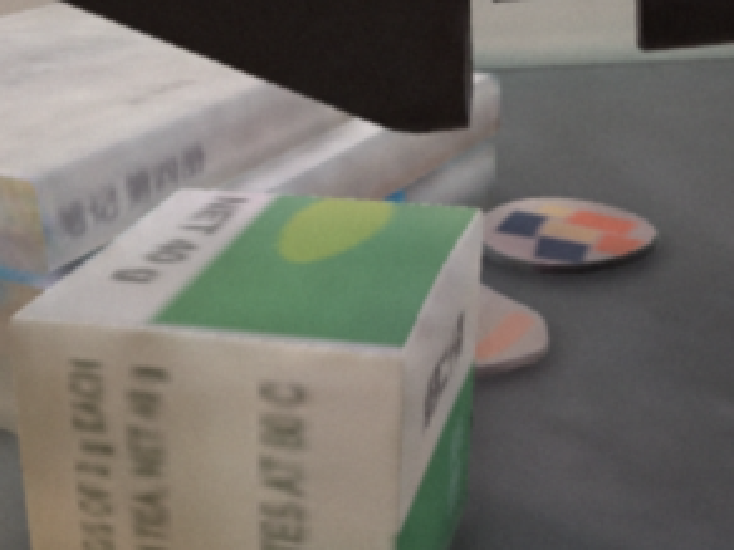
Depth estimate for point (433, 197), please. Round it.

It's about 18 inches away.

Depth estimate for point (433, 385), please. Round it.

It's about 10 inches away.

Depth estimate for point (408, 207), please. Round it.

It's about 11 inches away.

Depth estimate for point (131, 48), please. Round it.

It's about 17 inches away.

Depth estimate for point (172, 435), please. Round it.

It's about 9 inches away.

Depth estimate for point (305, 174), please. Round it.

It's about 15 inches away.

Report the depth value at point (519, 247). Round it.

Maybe 18 inches.

